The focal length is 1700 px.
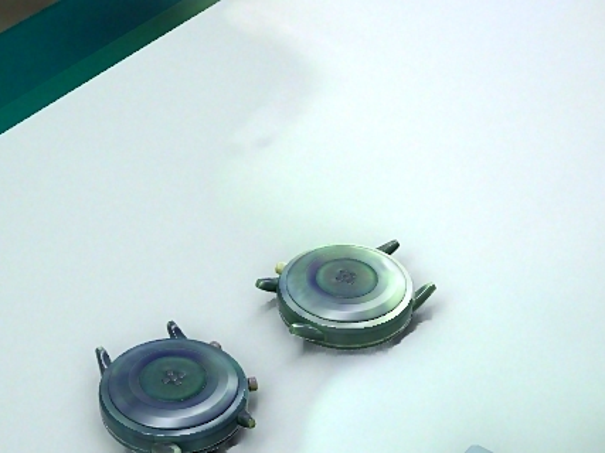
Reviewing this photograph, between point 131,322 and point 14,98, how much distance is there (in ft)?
0.52

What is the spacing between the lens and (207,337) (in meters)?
0.61

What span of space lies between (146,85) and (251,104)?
48 millimetres

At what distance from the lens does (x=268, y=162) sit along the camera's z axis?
69.8 cm

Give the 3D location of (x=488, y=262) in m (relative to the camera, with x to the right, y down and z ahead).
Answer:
(0.071, 0.014, 0.649)

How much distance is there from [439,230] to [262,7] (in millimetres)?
183

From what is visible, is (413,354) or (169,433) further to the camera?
(413,354)

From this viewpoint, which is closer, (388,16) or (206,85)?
(206,85)

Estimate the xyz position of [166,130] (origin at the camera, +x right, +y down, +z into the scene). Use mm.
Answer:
(-57, -40, 713)

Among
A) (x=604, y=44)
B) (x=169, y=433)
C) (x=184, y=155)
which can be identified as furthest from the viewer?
(x=604, y=44)

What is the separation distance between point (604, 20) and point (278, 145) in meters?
0.19

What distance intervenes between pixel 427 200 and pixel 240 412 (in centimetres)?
15.3

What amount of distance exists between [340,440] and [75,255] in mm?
138

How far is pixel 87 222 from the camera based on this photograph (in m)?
0.66

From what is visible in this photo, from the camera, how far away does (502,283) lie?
0.64 m

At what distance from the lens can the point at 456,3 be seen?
805 mm

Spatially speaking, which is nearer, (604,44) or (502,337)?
(502,337)

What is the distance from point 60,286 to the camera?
63.1 cm

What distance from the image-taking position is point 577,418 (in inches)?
22.93

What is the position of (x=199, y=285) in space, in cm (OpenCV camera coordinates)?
(-3.9, 2.2, 63.4)

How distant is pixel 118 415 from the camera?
560mm

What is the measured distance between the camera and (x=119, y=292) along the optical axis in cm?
62.9

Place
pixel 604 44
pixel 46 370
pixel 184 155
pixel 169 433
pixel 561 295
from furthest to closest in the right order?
pixel 604 44
pixel 184 155
pixel 561 295
pixel 46 370
pixel 169 433
